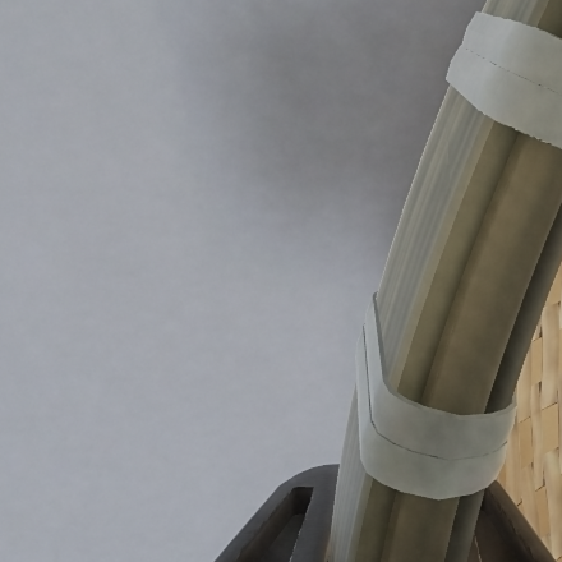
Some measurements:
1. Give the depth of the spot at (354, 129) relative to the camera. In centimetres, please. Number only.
12.7
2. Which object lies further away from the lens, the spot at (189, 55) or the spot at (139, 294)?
spot at (139, 294)
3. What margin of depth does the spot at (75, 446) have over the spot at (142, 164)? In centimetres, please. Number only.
3.0
